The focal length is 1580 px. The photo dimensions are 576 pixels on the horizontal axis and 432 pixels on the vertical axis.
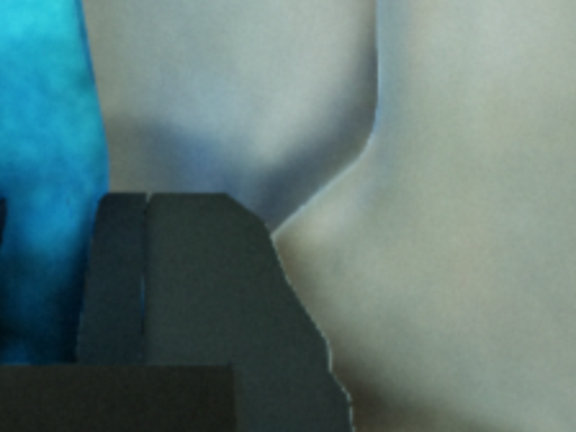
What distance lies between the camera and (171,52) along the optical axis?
16.4 cm

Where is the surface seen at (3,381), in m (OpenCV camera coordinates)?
(-0.013, 0.008, 0.073)

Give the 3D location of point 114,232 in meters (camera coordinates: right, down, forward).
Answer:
(-0.015, 0.001, 0.139)

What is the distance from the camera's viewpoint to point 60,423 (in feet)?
0.233

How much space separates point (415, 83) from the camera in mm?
128

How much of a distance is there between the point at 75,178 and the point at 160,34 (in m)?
0.027

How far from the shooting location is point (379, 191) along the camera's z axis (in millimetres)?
134

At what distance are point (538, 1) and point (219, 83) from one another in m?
0.050

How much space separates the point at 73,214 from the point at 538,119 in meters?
0.043

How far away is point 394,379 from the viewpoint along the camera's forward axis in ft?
0.455

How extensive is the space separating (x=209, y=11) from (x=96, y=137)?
2.3 cm

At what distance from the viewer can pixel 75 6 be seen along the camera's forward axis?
14.3 cm

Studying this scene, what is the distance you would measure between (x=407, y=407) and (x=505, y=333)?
0.044 ft

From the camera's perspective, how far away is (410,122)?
0.424ft

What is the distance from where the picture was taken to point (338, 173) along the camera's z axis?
15.3 centimetres

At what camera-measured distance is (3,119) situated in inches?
5.54

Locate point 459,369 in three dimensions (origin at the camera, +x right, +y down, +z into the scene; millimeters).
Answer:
(14, 13, 134)
